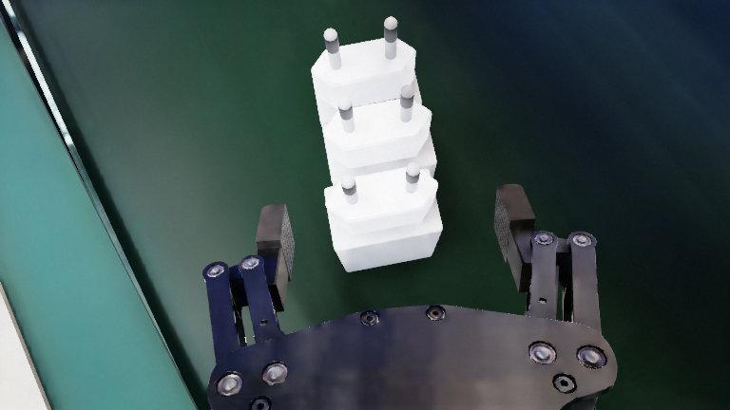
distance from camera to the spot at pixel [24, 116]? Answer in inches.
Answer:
That's 9.3 in.
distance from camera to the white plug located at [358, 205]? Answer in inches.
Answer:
That's 6.3 in.
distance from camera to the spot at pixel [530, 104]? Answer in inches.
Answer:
That's 9.4 in.
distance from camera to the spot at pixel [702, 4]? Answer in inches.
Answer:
That's 9.8 in.
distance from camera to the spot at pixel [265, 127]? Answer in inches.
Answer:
That's 9.6 in.
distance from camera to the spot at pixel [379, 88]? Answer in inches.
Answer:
That's 7.1 in.
